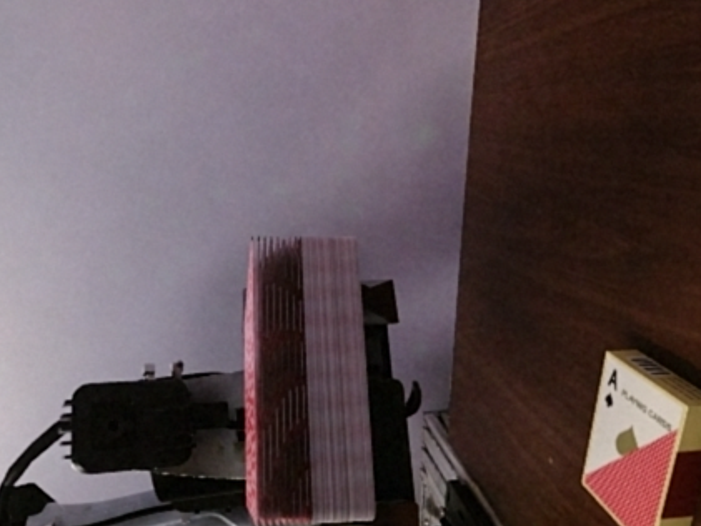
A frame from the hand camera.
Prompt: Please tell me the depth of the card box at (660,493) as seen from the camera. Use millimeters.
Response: Somewhere near 311 mm.

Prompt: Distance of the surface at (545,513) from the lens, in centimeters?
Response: The surface at (545,513) sits about 46 cm away.

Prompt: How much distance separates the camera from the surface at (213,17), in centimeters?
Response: Maybe 60 cm.

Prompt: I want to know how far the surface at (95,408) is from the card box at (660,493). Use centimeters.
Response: Around 28 cm.

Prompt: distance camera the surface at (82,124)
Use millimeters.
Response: Maybe 592 mm.

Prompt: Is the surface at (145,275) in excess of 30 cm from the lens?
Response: Yes

